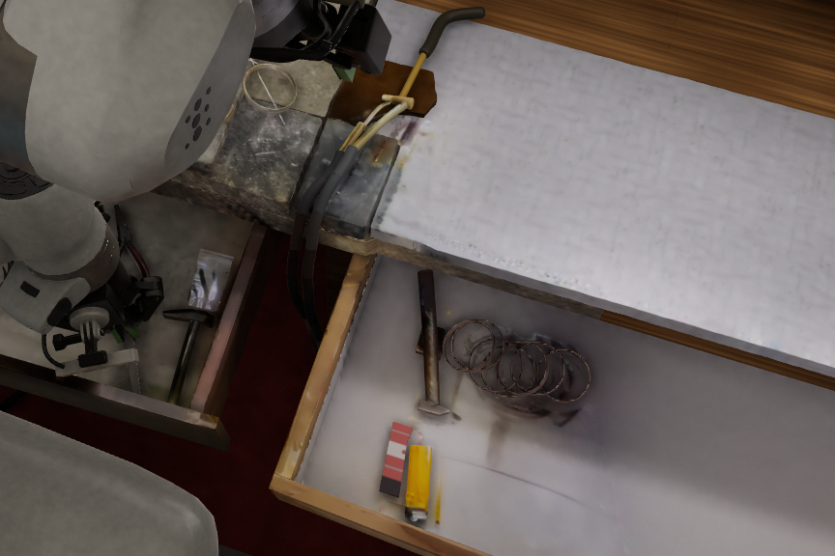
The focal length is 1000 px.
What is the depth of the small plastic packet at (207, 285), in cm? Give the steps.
Actual span ≈ 7.5 cm
Opposite edges: (202, 308), (217, 252)
Apparent span = √((217 - 202)² + (308 - 252)²) = 58 px
Distance from the camera = focal length × actual span / apparent span = 1000 × 7.5 / 58 = 129.3 cm
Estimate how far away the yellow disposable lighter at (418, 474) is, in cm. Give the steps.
Actual span ≈ 8.1 cm
Opposite edges: (415, 521), (420, 446)
Apparent span = √((420 - 415)² + (521 - 446)²) = 75 px
Distance from the camera = focal length × actual span / apparent span = 1000 × 8.1 / 75 = 108.0 cm
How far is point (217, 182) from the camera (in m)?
1.082
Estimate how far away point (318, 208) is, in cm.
105.1
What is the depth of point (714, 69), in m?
1.202
